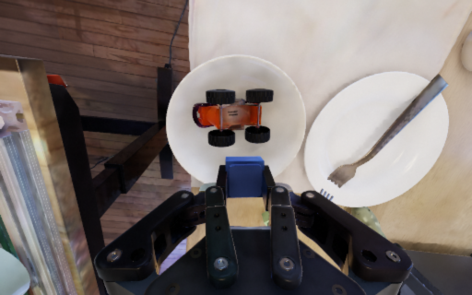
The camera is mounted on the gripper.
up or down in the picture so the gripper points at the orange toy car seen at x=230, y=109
up
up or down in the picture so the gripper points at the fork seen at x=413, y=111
up
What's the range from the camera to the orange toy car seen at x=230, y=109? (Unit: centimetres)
20.3 cm
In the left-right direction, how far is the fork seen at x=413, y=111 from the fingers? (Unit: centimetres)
right: 19.1 cm
